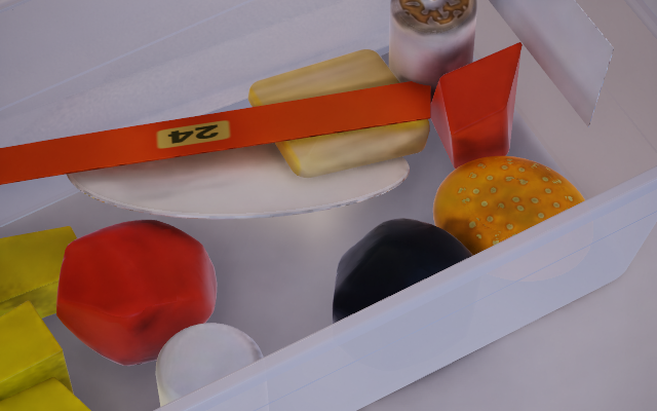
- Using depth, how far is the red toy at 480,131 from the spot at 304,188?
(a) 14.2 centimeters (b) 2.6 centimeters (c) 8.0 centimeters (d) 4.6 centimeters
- c
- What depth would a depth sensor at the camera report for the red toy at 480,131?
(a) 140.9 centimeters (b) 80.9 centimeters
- b
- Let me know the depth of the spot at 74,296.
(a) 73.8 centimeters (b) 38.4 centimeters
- a
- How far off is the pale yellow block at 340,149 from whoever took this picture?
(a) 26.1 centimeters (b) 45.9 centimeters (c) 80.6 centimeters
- c
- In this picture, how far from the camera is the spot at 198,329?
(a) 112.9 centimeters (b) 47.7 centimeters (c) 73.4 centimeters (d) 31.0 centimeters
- c
